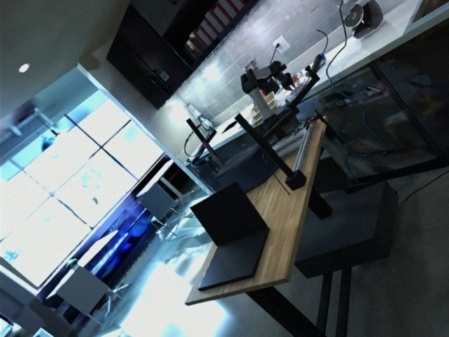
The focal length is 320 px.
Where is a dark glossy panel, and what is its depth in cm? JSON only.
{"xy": [403, 144], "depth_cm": 192.6}
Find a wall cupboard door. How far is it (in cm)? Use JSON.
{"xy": [130, 29], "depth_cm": 289.9}
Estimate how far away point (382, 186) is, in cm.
181.3
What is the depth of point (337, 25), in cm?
225.3
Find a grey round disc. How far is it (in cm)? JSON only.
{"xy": [349, 20], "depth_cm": 191.8}
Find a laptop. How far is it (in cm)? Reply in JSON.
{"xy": [236, 234], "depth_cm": 147.0}
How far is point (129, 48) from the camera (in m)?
3.091
